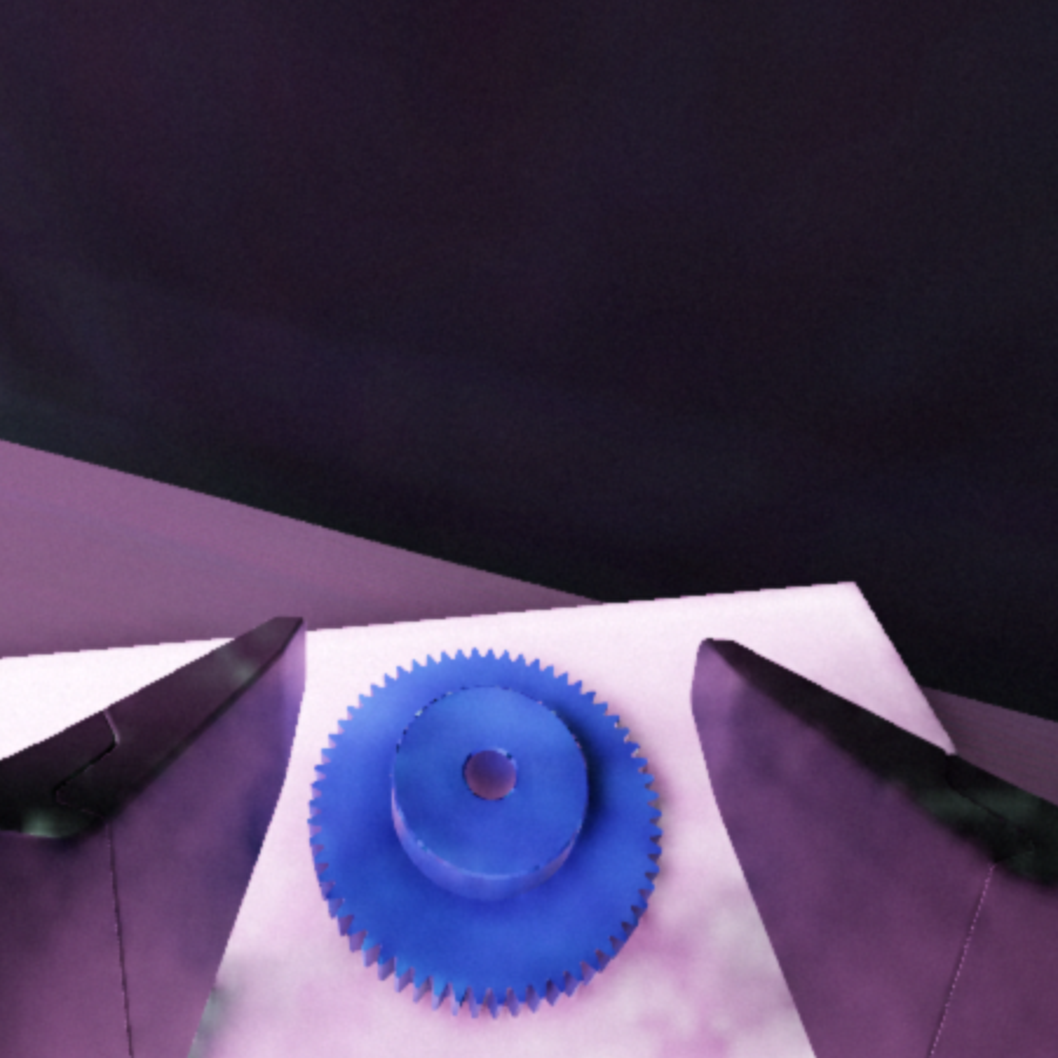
Find the distance between the large blue disc @ (470, 897) and the camera. (Unit: centimeters) No need to be exact. Reply in plain English.
Depth: 13 centimetres.
open gripper how much for the large blue disc @ (470, 897), in centimeters? No need to be exact. Reply in plain English.
It measures about 6 centimetres.
